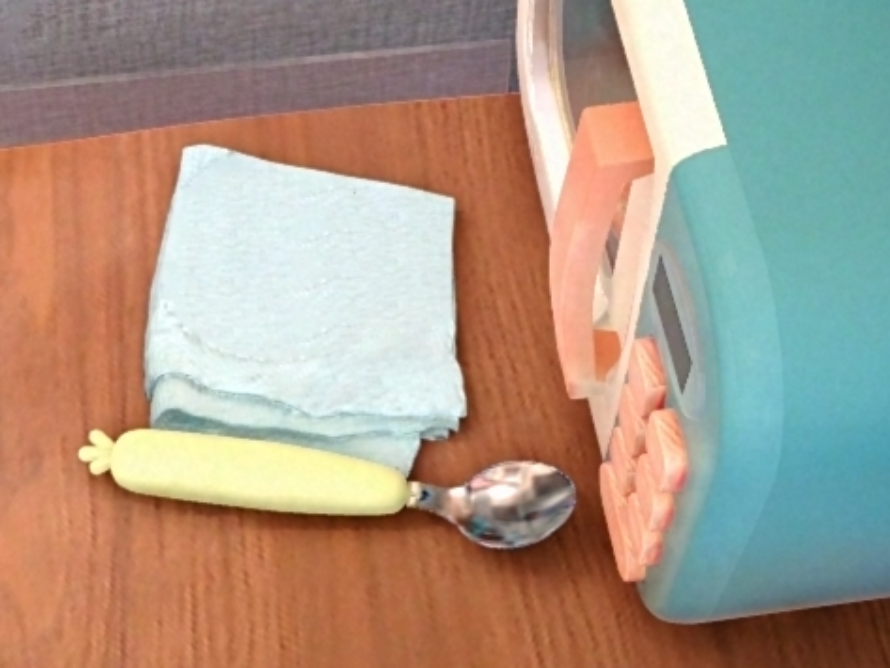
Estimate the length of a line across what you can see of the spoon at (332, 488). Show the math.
True size ≈ 14.9 cm
Opposite edges: (90, 468), (573, 509)
Size in pixels = √((573 - 90)² + (509 - 468)²) = 485 px
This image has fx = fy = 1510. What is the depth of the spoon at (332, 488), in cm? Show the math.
Distance = focal length · true size / size in pixels = 1510 · 14.9 / 485 = 46.4 cm
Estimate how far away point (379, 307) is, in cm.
49.6
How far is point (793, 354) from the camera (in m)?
0.320
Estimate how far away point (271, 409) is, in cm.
47.7
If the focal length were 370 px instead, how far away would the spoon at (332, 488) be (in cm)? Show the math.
Distance = focal length · true size / size in pixels = 370 · 14.9 / 485 = 11.4 cm
